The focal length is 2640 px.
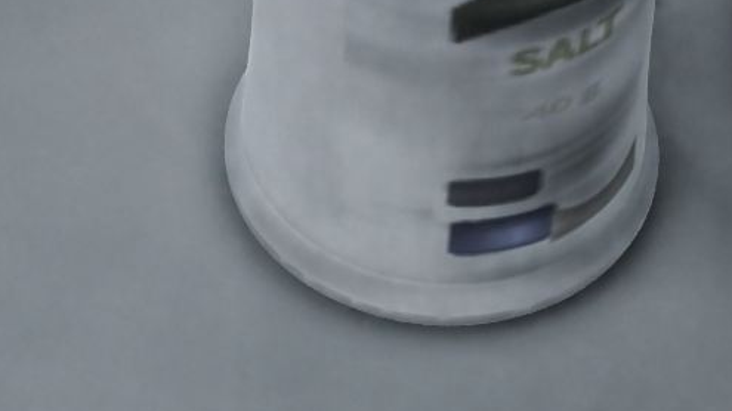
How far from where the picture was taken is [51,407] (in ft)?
0.866

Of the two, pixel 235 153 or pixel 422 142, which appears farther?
pixel 235 153

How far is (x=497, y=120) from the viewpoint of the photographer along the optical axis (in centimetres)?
25.0

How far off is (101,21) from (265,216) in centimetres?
3.6

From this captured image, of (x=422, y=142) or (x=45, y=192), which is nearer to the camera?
(x=422, y=142)

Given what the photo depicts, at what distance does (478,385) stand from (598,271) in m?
0.018

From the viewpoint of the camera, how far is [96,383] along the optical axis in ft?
0.873

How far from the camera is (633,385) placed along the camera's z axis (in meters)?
0.268

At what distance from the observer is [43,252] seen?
0.276 meters

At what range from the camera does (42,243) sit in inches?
10.89

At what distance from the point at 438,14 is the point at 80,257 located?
5.6 cm

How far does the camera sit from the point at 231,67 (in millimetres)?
292

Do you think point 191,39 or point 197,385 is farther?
point 191,39

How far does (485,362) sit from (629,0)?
1.68 inches

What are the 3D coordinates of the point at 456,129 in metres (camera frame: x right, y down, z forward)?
(0.009, -0.007, 0.251)

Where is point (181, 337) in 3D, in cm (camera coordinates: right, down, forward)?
(-1.9, 1.4, 27.0)

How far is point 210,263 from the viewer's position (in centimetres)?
27.6

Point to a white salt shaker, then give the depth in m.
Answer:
(518,79), 0.246 m
